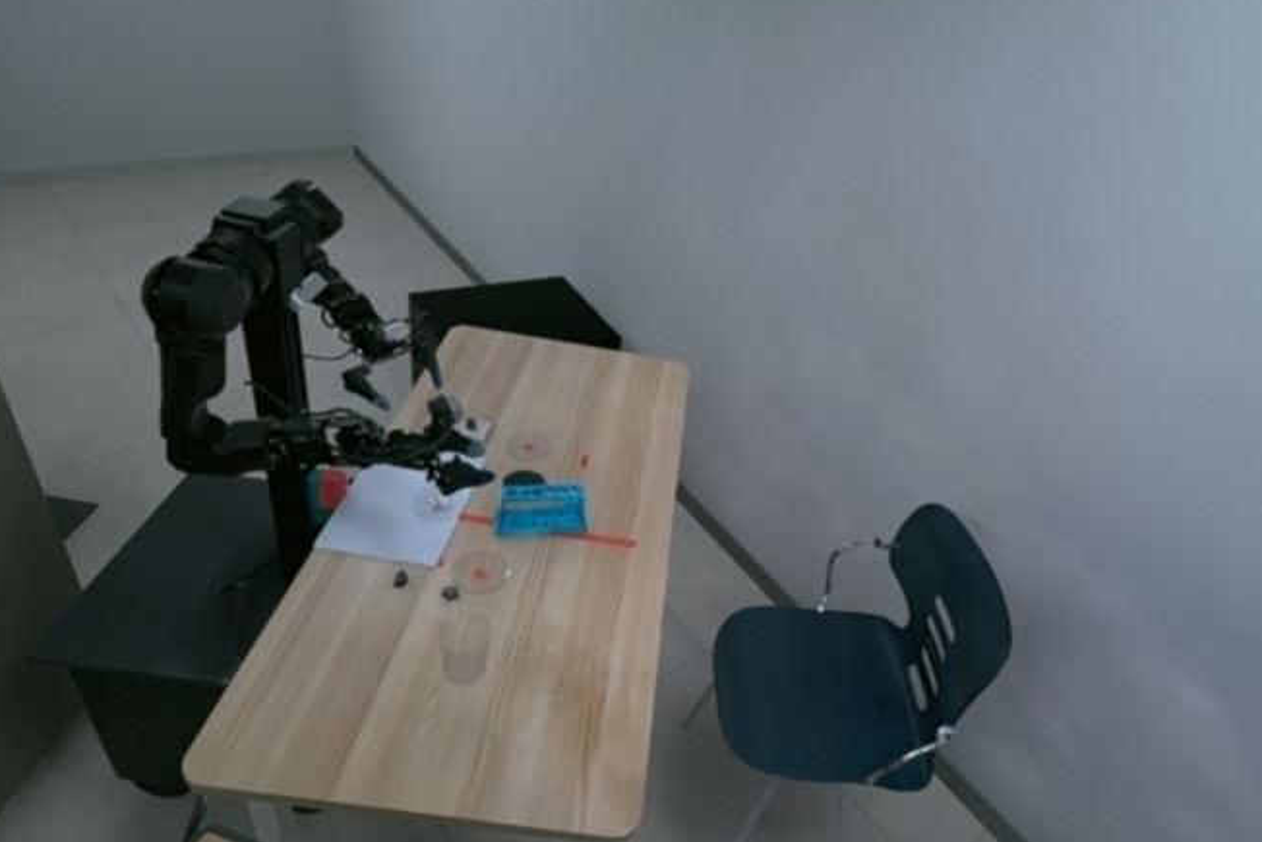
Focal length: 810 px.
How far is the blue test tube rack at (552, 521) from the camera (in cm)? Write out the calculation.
Actual size ≈ 15.7 cm
Edge pixels: (495, 512), (582, 506)
Size in the image = √((582 − 495)² + (512 − 506)²) = 87 px
Distance = focal length × actual size ÷ size in the image = 810 × 15.7 ÷ 87 = 146.2 cm
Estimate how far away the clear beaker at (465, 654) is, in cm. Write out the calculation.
Actual size ≈ 11.3 cm
Edge pixels: (465, 609), (465, 686)
Size in the image = 686 − 609 = 77 px
Distance = focal length × actual size ÷ size in the image = 810 × 11.3 ÷ 77 = 118.9 cm
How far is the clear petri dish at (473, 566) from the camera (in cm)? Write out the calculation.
Actual size ≈ 9.9 cm
Edge pixels: (450, 572), (510, 572)
Size in the image = 510 − 450 = 60 px
Distance = focal length × actual size ÷ size in the image = 810 × 9.9 ÷ 60 = 133.7 cm
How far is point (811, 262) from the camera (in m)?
1.997
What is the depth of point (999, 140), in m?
1.532
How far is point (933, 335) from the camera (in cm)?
176.1
